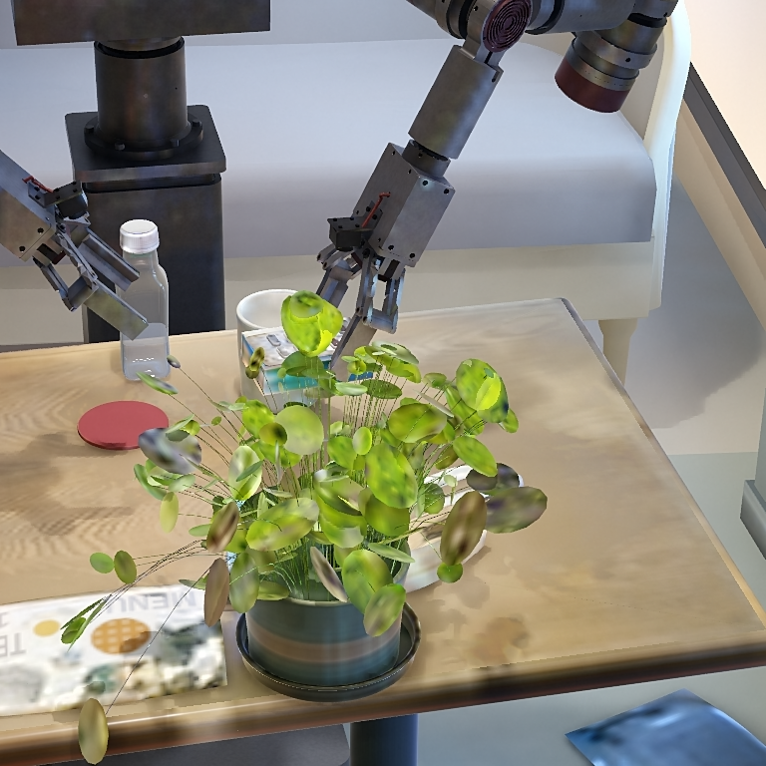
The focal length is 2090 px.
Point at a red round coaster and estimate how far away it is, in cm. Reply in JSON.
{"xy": [115, 426], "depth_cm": 206.6}
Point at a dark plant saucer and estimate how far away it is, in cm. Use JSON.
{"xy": [365, 687], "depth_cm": 169.9}
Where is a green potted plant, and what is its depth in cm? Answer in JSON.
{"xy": [306, 613], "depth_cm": 165.1}
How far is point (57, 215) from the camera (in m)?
1.822
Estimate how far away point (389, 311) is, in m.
1.877
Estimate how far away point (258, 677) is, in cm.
171.8
